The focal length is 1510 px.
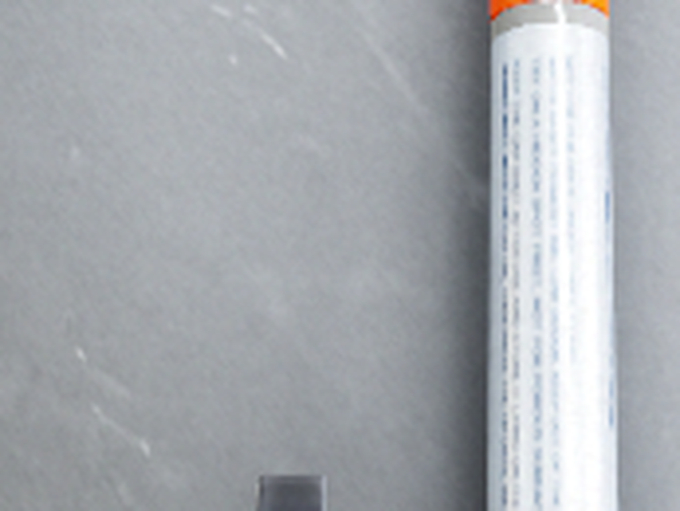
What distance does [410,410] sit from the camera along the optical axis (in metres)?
0.229

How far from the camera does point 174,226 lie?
0.237m

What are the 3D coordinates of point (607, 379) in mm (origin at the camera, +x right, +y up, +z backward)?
(38, -18, -215)

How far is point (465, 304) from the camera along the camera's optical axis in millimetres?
233

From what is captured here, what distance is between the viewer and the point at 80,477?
0.227m

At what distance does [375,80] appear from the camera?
0.794 ft

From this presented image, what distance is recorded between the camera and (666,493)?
0.740ft

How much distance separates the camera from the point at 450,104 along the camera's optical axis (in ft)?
0.790

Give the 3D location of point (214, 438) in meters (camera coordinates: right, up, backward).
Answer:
(-0.019, -0.028, -0.229)

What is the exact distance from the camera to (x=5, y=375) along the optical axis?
23.1 centimetres

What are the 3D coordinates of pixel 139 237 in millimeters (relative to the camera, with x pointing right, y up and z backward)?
(-31, 3, -236)

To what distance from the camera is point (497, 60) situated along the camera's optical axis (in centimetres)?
22.9
